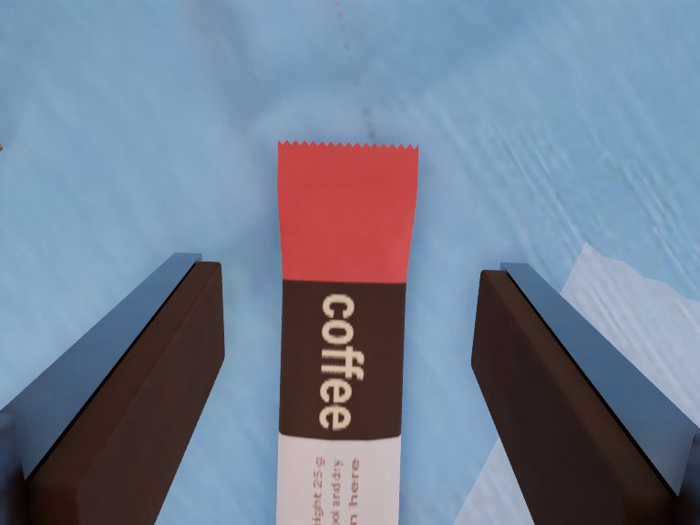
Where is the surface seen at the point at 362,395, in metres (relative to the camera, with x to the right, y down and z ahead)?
(0.002, 0.020, 0.090)

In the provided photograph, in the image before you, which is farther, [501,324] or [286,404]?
[286,404]

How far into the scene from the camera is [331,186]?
93 mm

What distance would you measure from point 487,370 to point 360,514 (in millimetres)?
33

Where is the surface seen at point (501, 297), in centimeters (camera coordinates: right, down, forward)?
(1.8, 0.4, 7.2)

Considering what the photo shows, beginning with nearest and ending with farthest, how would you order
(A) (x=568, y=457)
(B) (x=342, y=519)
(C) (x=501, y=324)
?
(A) (x=568, y=457)
(C) (x=501, y=324)
(B) (x=342, y=519)

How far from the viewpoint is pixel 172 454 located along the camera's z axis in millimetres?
60

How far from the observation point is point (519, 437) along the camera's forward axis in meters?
0.062

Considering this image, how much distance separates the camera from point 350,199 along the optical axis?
3.65 inches

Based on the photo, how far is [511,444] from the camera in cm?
6.5

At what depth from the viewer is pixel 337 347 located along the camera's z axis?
0.090 metres

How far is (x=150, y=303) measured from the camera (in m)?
0.065

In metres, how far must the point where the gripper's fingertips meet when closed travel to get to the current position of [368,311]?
0.006

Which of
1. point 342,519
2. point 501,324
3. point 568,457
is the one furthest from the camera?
point 342,519

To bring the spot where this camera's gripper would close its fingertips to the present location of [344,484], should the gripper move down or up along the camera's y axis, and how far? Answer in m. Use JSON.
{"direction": "down", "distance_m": 0.026}

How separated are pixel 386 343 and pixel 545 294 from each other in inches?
1.09

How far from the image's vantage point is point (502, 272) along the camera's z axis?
8.1cm

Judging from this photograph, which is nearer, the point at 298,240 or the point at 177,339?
the point at 177,339

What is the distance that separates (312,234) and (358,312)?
1.4 centimetres

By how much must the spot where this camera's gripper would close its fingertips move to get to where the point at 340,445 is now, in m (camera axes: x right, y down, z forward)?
(-0.001, 0.020, 0.006)

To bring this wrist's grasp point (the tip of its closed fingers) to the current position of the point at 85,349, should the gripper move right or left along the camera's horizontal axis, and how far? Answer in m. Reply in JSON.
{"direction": "left", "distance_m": 0.024}

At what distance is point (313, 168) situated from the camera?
0.093 m

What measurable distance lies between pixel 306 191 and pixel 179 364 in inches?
1.55

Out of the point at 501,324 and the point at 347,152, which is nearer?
the point at 501,324

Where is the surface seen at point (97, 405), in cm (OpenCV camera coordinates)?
(-2.0, 1.1, 4.7)
